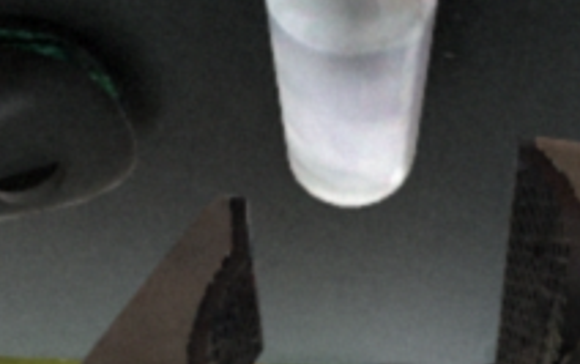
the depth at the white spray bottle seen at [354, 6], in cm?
12.7 centimeters

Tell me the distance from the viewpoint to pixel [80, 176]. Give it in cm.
20.1 centimeters

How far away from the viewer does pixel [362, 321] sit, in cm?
38.2 centimeters

